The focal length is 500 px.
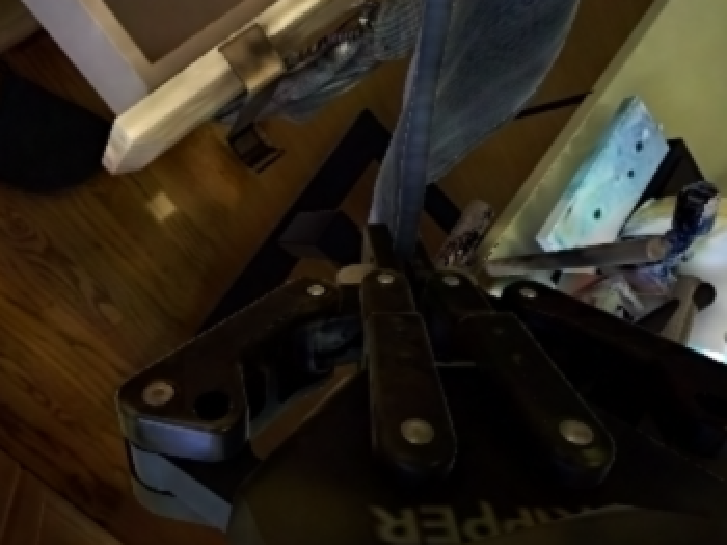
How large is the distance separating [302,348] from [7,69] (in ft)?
3.442

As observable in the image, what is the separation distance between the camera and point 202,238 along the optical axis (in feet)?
3.513

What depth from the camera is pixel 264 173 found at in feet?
3.711

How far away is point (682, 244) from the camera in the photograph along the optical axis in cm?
35.3

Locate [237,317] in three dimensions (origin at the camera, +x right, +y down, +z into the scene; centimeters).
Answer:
(-2.8, 1.0, 10.8)

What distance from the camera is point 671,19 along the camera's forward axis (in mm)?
513

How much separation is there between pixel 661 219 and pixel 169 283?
35.43 inches

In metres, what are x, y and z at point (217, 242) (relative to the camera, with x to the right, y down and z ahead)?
(-0.324, -0.064, 1.087)

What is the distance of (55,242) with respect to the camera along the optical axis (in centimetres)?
93.0

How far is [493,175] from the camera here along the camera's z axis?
1.467 m

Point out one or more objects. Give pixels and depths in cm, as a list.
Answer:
- dark pot holder [38, 148]: 89.7 cm

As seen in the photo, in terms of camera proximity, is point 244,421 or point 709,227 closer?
point 244,421

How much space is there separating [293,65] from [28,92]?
0.728m

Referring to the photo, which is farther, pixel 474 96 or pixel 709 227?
pixel 709 227

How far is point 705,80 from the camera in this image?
1.797 feet

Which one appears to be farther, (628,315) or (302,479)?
(628,315)

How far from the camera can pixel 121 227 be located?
98.8 centimetres

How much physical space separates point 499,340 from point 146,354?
1.059 m
